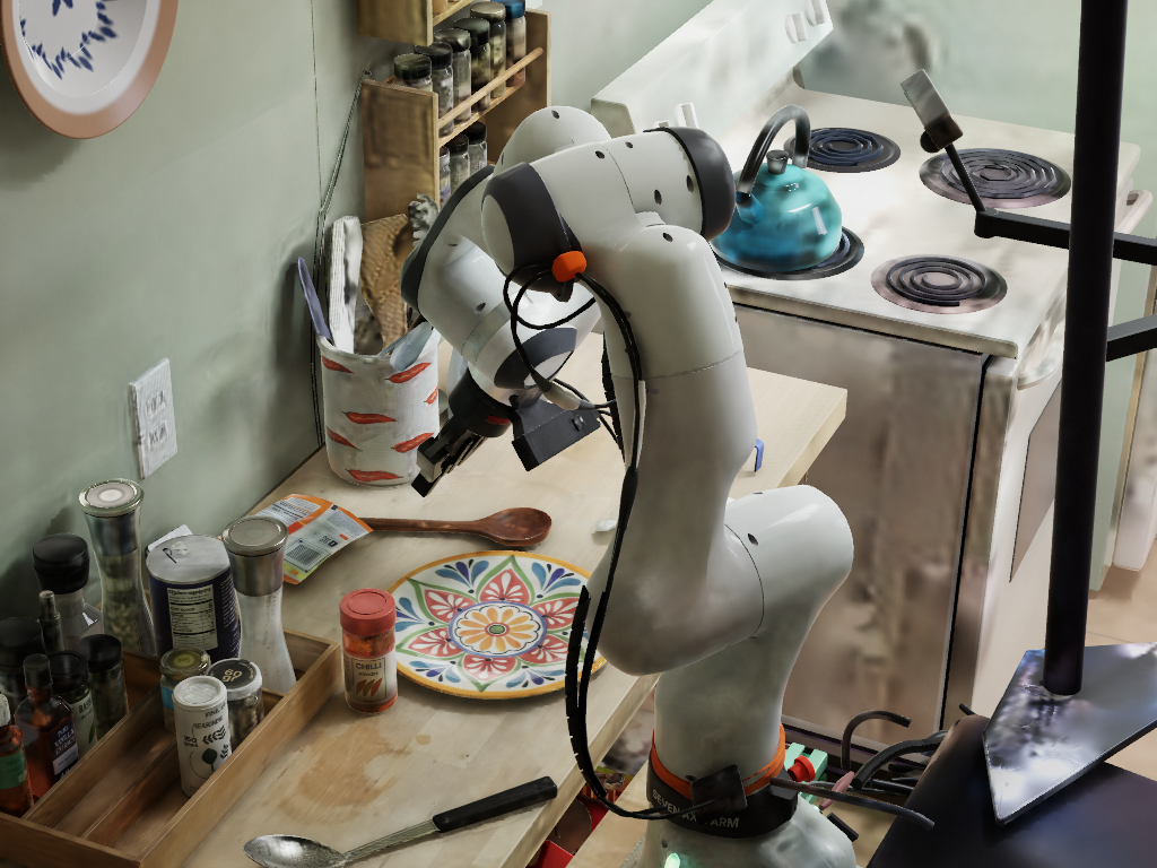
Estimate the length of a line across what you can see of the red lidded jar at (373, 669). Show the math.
True span ≈ 5.2 cm
Endpoints: (344, 671), (396, 669)
Apparent span = √((396 - 344)² + (671 - 669)²) = 52 px
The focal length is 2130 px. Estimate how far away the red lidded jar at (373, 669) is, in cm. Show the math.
Distance = focal length · true span / apparent span = 2130 · 5.2 / 52 = 213.0 cm
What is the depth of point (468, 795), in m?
2.029
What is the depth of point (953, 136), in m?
2.095
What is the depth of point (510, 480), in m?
2.525
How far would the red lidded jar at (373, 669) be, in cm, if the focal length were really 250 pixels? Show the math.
Distance = focal length · true span / apparent span = 250 · 5.2 / 52 = 25.0 cm
